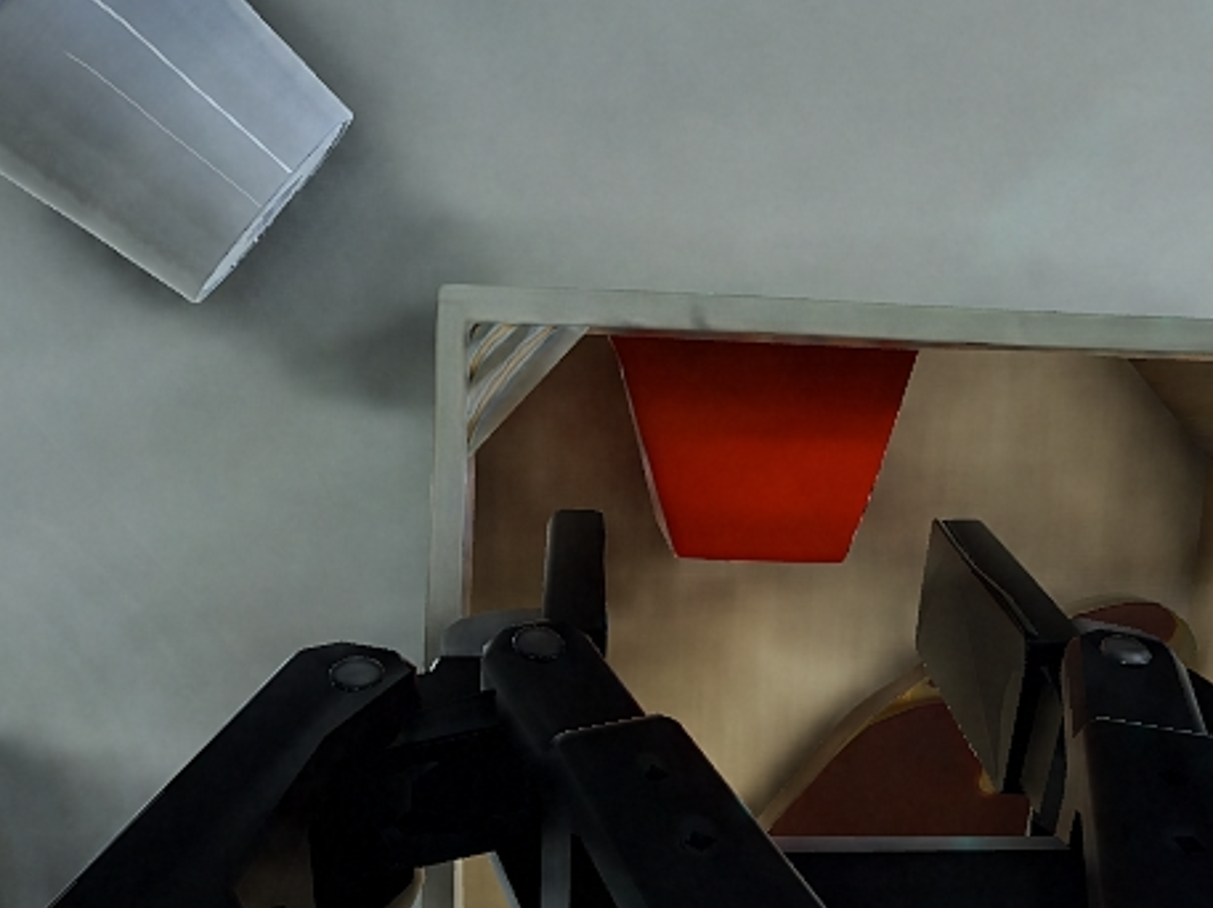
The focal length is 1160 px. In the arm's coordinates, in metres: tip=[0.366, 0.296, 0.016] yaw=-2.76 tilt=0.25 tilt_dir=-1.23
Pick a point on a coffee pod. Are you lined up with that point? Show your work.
Coffee pod: pixel (165, 51)
Where the gripper would land: (730, 535)
Error right in the picture ≈ -0.081 m
Error up in the picture ≈ 0.068 m
Picture right, in the arm's axes = (cos(yaw), sin(yaw)) = (cos(-2.76), sin(-2.76)) = (-0.928, -0.372)
Picture up, in the arm's axes = (-sin(yaw), cos(yaw)) = (0.372, -0.928)
Move = error right × picture right + error up × picture up = -0.081 × (-0.928, -0.372) + 0.068 × (0.372, -0.928) = (0.100, -0.033) m
Target = tip + move = (0.366, 0.296) + (0.100, -0.033) = (0.466, 0.263) m
Distance to move = √(0.100² + (-0.033)²) = 0.105 m
Lined up (within 0.02 m)? 0.105 ≥ 0.02, so no
